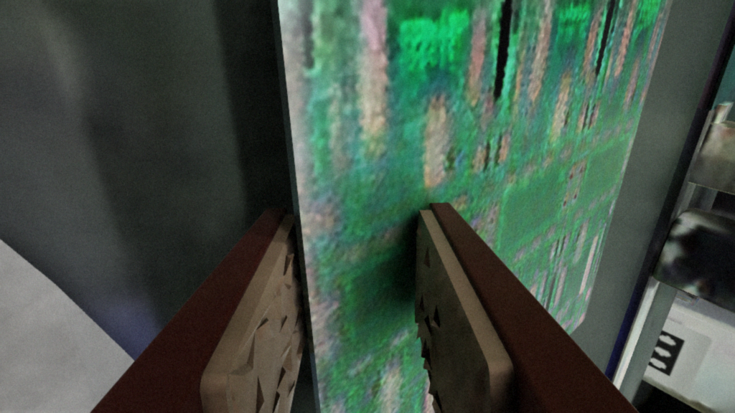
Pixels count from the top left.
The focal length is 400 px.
- How far away does the point at (585, 297) sit from the point where this was shot? Use centimeters. No need to be exact. Tell me briefly.
- The point at (585, 297) sits about 16 centimetres away.
- How far away does the point at (112, 192) sit from the point where this was shot? Use centimeters. No need to be exact. Tell me briefly.
- The point at (112, 192) sits about 7 centimetres away.
- How far away does the point at (463, 35) sit from the point where this was shot? Use centimeters. No need to be exact. Tell me briefly.
- The point at (463, 35) sits about 6 centimetres away.
- How far away does the point at (342, 327) sit from the point where this was shot? Use centimeters. No need to be exact. Tell me briefly.
- The point at (342, 327) sits about 7 centimetres away.
- How far away does the point at (161, 380) sit from the point where this was shot? Use centimeters. No need to be exact. Tell me briefly.
- The point at (161, 380) sits about 3 centimetres away.
- How far away does the point at (627, 170) sit from the point where this was shot? Use centimeters. No need to be exact. Tell me briefly.
- The point at (627, 170) sits about 24 centimetres away.
- What's the range from the camera to the point at (589, 102)? Use centimeters. No need to be exact. Tell me briefly.
- I'd estimate 10 centimetres.
- In the actual world, the point at (112, 192) is how far from the point at (585, 297)? Use centimeters. No need to be exact. Tell me briefly.
- About 16 centimetres apart.
